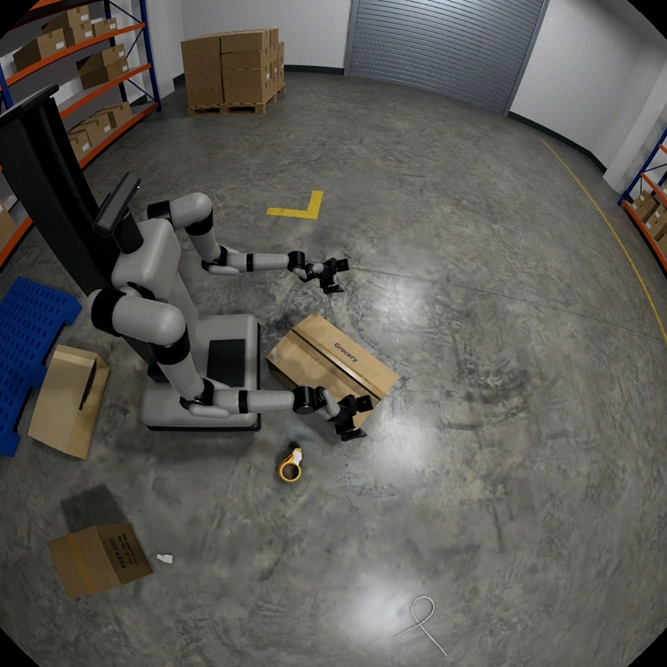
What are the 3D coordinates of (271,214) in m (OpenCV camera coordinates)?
(-0.405, -0.775, 1.866)

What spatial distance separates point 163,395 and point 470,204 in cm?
247.4

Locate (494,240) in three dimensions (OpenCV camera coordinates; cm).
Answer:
(119.6, -69.3, 198.5)

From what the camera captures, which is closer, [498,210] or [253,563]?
[253,563]

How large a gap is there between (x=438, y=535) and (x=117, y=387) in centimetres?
159.0

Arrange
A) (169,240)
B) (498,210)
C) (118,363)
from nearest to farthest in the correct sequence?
(169,240), (118,363), (498,210)

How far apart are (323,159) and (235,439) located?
2.240 metres

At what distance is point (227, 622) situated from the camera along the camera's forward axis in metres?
0.768

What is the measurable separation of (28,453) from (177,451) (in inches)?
37.95

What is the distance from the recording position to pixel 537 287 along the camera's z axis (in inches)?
70.60

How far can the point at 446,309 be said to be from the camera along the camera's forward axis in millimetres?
1605

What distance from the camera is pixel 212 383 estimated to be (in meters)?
0.741

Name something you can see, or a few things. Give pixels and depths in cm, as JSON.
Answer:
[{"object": "carton", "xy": [83, 561], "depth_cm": 59.9}]

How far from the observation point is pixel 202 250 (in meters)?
0.849

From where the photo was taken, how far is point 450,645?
749 mm

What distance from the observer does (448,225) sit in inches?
78.51

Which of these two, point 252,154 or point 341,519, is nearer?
point 341,519

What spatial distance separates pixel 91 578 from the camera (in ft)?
1.884
